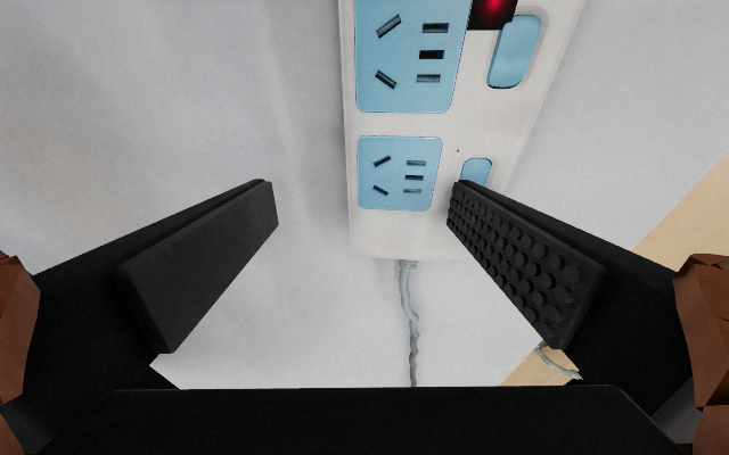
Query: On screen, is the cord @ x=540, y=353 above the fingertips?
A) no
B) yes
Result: A
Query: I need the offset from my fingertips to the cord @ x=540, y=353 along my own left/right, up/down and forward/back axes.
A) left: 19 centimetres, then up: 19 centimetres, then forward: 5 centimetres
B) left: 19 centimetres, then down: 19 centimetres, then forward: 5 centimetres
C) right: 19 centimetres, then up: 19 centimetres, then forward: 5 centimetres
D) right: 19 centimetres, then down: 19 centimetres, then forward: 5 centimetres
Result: D
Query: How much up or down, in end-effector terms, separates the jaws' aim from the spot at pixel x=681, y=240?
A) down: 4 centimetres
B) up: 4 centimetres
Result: A
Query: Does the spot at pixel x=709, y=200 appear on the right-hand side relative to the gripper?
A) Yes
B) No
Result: A
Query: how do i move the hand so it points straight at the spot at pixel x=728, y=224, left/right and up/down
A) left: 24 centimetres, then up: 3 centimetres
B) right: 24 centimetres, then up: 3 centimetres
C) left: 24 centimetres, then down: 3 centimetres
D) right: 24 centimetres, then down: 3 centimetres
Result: D
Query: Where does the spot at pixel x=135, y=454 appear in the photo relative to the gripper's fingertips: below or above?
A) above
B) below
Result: B
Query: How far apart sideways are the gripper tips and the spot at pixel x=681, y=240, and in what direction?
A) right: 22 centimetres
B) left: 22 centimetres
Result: A
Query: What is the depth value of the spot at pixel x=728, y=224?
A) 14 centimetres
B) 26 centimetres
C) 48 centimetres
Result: A
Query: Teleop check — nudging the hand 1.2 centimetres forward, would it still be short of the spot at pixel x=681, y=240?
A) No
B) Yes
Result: B
